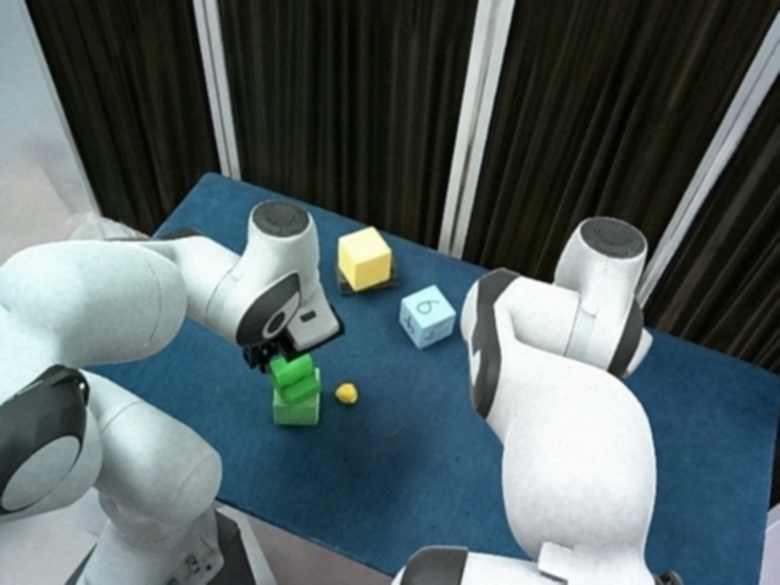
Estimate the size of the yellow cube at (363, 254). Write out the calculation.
Actual size ≈ 10.3 cm
Endpoints: (355, 232), (374, 283)
Size in the image = √((374 − 355)² + (283 − 232)²) = 54 px
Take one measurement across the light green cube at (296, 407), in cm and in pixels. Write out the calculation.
Actual size ≈ 7.1 cm
Endpoints: (273, 406), (317, 409)
Size in the image = √((317 − 273)² + (409 − 406)²) = 44 px
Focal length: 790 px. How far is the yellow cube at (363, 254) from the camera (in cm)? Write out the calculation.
Depth = focal length × actual size / size in the image = 790 × 10.3 / 54 = 150.7 cm
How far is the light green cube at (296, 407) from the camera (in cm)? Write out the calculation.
Depth = focal length × actual size / size in the image = 790 × 7.1 / 44 = 127.5 cm
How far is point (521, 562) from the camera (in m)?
0.513
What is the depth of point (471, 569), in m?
0.499
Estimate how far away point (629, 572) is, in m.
0.494
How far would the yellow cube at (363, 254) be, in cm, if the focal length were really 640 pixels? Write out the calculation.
Depth = focal length × actual size / size in the image = 640 × 10.3 / 54 = 122.1 cm
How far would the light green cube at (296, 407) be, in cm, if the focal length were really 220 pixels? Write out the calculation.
Depth = focal length × actual size / size in the image = 220 × 7.1 / 44 = 35.5 cm
